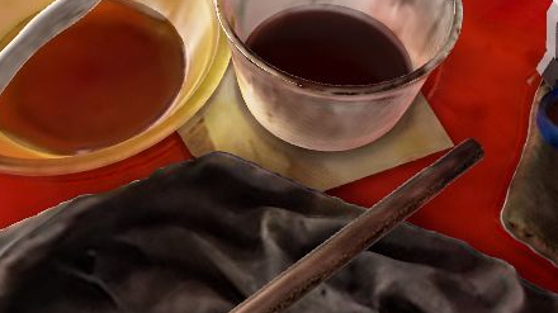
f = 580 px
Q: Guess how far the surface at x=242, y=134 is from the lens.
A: About 29.7 centimetres
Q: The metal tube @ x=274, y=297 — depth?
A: About 22.0 centimetres
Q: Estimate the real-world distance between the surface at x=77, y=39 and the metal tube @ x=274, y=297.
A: About 18.3 centimetres
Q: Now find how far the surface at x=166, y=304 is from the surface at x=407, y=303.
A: About 10.1 centimetres
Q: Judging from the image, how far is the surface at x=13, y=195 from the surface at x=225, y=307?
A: About 11.9 centimetres
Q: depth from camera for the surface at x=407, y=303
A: About 24.7 centimetres
